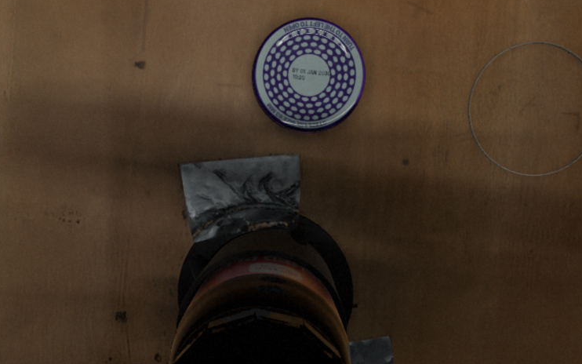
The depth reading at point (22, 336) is 10.6 inches.
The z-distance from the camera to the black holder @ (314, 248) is 10.5 inches.
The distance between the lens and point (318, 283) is 7.8 inches.
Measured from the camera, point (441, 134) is 10.9 inches away.
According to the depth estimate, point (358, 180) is 10.8 inches from the camera.
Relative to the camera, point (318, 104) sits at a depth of 10.5 inches.
